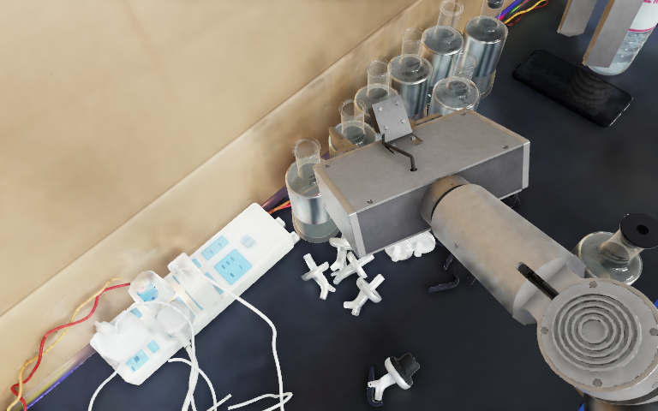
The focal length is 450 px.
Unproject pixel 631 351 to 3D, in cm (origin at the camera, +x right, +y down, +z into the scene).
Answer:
(13.6, 6.6, 20.2)

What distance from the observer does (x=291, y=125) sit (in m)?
0.535

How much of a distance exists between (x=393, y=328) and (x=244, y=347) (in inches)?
6.60

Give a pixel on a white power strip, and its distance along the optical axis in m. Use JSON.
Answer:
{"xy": [249, 247], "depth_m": 0.528}

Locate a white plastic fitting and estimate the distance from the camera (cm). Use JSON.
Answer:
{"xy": [349, 269], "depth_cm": 51.9}

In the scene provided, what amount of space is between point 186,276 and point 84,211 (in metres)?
0.116

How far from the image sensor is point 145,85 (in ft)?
1.158

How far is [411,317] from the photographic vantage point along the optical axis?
0.508 metres

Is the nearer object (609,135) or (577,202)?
(577,202)

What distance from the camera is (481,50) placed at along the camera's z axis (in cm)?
59.3

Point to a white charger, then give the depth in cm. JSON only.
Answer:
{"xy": [123, 344], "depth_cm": 44.8}

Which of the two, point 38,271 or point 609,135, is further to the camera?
point 609,135

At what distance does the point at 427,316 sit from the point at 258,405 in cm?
20.7

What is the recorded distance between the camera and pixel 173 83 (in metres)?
0.372

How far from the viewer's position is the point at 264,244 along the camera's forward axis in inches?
20.85

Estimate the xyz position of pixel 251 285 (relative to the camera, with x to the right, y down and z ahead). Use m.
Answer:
(-0.093, 0.096, 0.538)

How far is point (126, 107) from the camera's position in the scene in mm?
354

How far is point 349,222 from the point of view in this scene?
319mm

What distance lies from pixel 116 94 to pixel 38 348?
0.967 feet

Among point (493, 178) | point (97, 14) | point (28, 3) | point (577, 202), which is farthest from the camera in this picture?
point (577, 202)
